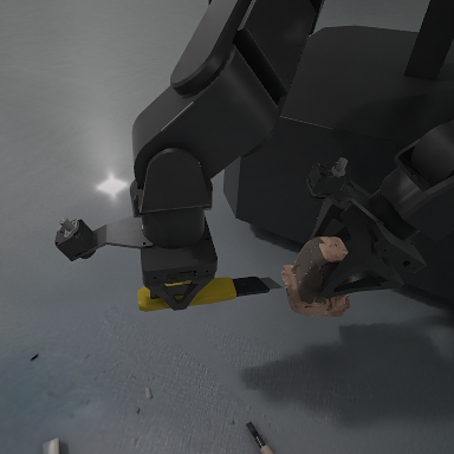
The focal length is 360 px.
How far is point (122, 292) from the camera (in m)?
0.598
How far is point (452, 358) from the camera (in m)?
0.501
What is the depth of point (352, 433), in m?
0.431
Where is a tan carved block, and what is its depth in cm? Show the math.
Location: (318, 255)
Edges: (312, 239), (317, 314)
Size in the image = √((317 - 312)² + (314 - 239)²) = 75 px
True size ≈ 9.0 cm
Depth = focal length · true size / size in the image = 360 · 9.0 / 75 = 43.2 cm
